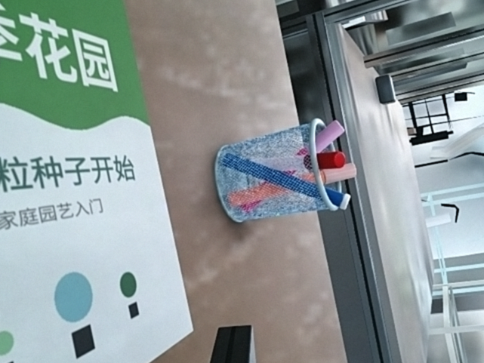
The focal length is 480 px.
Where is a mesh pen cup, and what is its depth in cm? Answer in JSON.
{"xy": [221, 184], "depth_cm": 47.0}
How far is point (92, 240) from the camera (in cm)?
21.8
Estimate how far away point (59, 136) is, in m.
0.211
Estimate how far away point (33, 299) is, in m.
0.183
